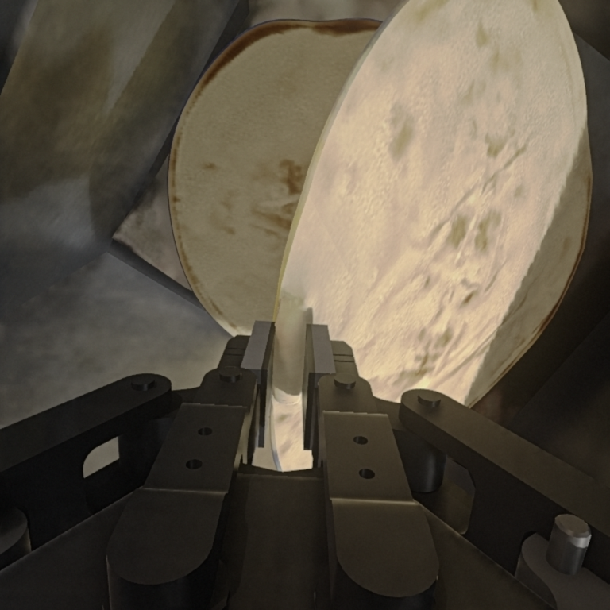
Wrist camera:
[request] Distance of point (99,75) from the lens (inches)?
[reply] 7.6 in.
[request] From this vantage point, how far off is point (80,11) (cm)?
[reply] 15.6 cm.
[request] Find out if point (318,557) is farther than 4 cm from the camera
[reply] Yes.
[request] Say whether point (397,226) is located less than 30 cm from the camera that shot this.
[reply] Yes.
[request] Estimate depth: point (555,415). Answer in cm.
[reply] 35.7 cm.
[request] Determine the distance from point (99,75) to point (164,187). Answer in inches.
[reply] 6.0 in.
